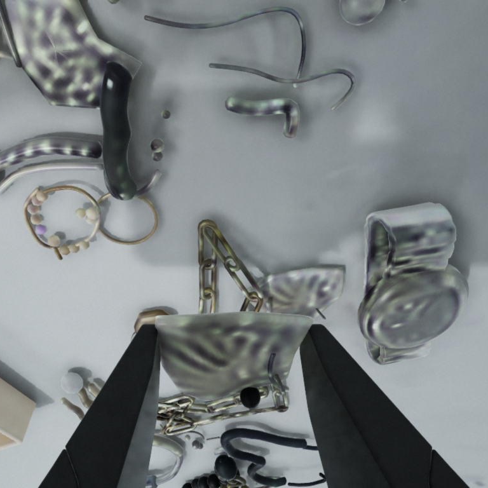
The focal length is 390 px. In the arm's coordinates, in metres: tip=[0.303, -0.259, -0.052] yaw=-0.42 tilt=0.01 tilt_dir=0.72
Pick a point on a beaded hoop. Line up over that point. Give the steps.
Beaded hoop: at (96, 212)
Where the gripper would land: (215, 231)
Error right in the image ≈ -0.039 m
Error up in the image ≈ 0.010 m
Image right, in the arm's axes = (cos(yaw), sin(yaw)) = (cos(-0.42), sin(-0.42)) = (0.913, -0.408)
Image up, in the arm's axes = (-sin(yaw), cos(yaw)) = (0.408, 0.913)
Move = error right × image right + error up × image up = -0.039 × (0.913, -0.408) + 0.010 × (0.408, 0.913) = (-0.032, 0.025) m
New position = tip + move = (0.303, -0.259) + (-0.032, 0.025) = (0.271, -0.234) m
Length of the move = √((-0.032)² + 0.025²) = 0.041 m
Already lined up (within 0.02 m)? 0.041 ≥ 0.02, so no
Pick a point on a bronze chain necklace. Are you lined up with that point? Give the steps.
Bronze chain necklace: at (240, 265)
Where the gripper would land: (215, 231)
Error right in the image ≈ 0.009 m
Error up in the image ≈ -0.013 m
Image right, in the arm's axes = (cos(yaw), sin(yaw)) = (cos(-0.42), sin(-0.42)) = (0.913, -0.408)
Image up, in the arm's axes = (-sin(yaw), cos(yaw)) = (0.408, 0.913)
Move = error right × image right + error up × image up = 0.009 × (0.913, -0.408) + (-0.013) × (0.408, 0.913) = (0.003, -0.016) m
New position = tip + move = (0.303, -0.259) + (0.003, -0.016) = (0.306, -0.275) m
Length of the move = √(0.003² + (-0.016)²) = 0.016 m
Lined up (within 0.02 m)? 0.016 < 0.02, so yes
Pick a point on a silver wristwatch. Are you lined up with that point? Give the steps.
Silver wristwatch: at (414, 284)
Where the gripper would land: (215, 231)
Error right in the image ≈ 0.068 m
Error up in the image ≈ -0.012 m
Image right, in the arm's axes = (cos(yaw), sin(yaw)) = (cos(-0.42), sin(-0.42)) = (0.913, -0.408)
Image up, in the arm's axes = (-sin(yaw), cos(yaw)) = (0.408, 0.913)
Move = error right × image right + error up × image up = 0.068 × (0.913, -0.408) + (-0.012) × (0.408, 0.913) = (0.057, -0.039) m
New position = tip + move = (0.303, -0.259) + (0.057, -0.039) = (0.360, -0.298) m
Length of the move = √(0.057² + (-0.039)²) = 0.069 m
Lined up (within 0.02 m)? 0.069 ≥ 0.02, so no
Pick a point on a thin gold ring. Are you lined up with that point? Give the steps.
Thin gold ring: at (128, 243)
Where the gripper would land: (215, 231)
Error right in the image ≈ -0.032 m
Error up in the image ≈ -0.007 m
Image right, in the arm's axes = (cos(yaw), sin(yaw)) = (cos(-0.42), sin(-0.42)) = (0.913, -0.408)
Image up, in the arm's axes = (-sin(yaw), cos(yaw)) = (0.408, 0.913)
Move = error right × image right + error up × image up = -0.032 × (0.913, -0.408) + (-0.007) × (0.408, 0.913) = (-0.032, 0.007) m
New position = tip + move = (0.303, -0.259) + (-0.032, 0.007) = (0.271, -0.252) m
Length of the move = √((-0.032)² + 0.007²) = 0.033 m
Lined up (within 0.02 m)? 0.033 ≥ 0.02, so no
